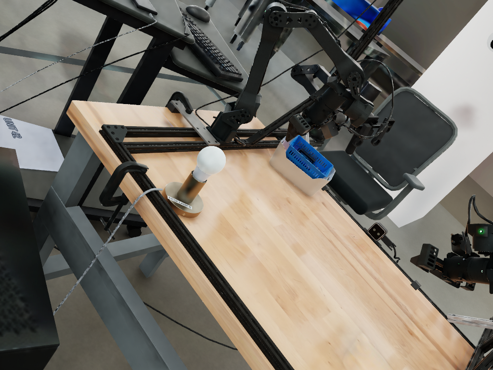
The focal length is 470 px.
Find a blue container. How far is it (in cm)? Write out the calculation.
Pixel: (298, 138)
Edges: (289, 143), (327, 176)
Apparent size = sqrt((327 - 289)^2 + (176 - 143)^2) = 50 px
Physical size ≈ 15.3 cm
Depth = focal length * physical size / apparent size = 470 * 15.3 / 50 = 143.8 cm
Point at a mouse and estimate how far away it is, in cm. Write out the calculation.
Pixel: (200, 11)
Edges: (186, 7), (210, 18)
Apparent size = sqrt((210 - 186)^2 + (18 - 7)^2) = 26 px
Physical size ≈ 11.3 cm
Depth = focal length * physical size / apparent size = 470 * 11.3 / 26 = 204.3 cm
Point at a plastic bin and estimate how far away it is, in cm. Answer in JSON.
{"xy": [284, 169], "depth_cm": 143.3}
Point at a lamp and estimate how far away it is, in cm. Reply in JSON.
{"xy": [174, 194], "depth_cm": 101.7}
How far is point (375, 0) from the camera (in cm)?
134.6
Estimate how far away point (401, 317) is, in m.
1.225
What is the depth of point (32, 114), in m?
2.355
